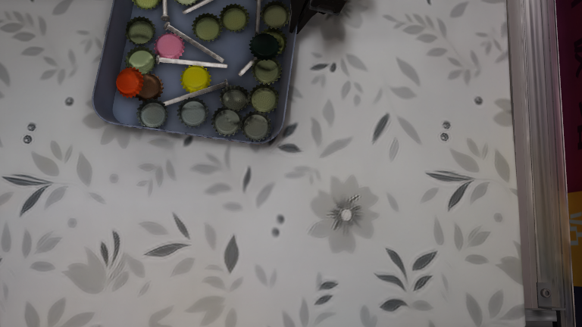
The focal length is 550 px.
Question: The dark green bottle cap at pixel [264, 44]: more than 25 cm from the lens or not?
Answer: Yes

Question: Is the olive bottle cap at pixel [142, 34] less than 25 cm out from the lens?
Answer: No

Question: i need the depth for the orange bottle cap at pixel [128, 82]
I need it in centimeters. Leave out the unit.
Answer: 55.1

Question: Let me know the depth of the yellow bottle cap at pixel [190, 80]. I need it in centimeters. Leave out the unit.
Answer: 56.1

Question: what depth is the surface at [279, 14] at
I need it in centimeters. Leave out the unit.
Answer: 58.4

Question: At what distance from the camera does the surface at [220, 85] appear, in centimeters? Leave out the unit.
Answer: 56.1

